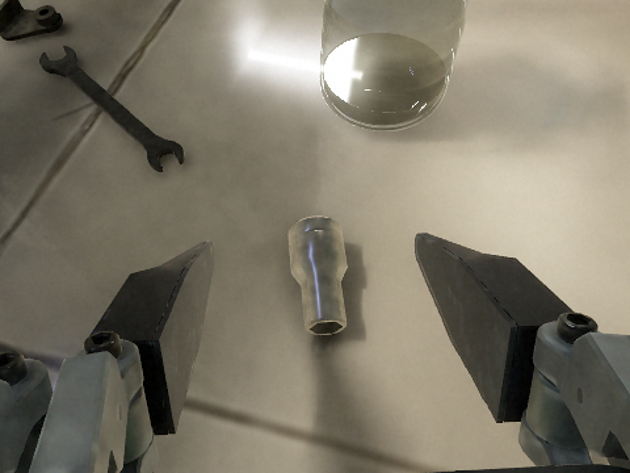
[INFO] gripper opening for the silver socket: 18 mm
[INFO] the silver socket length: 44 mm
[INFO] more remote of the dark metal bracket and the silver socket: the dark metal bracket
